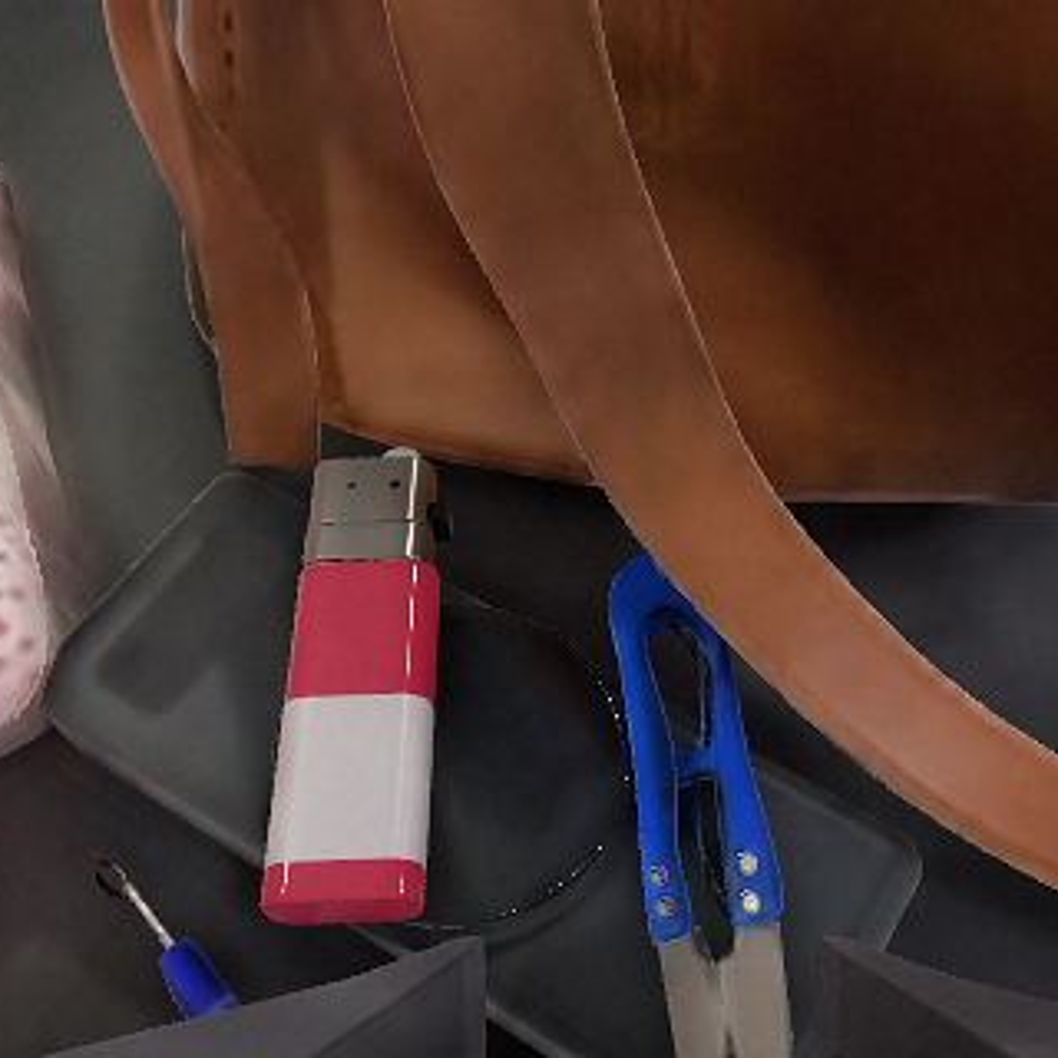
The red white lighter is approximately 2.3 centimetres in width.
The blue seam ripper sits 20.5 centimetres from the camera.
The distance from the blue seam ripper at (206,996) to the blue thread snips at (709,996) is 8.3 centimetres.
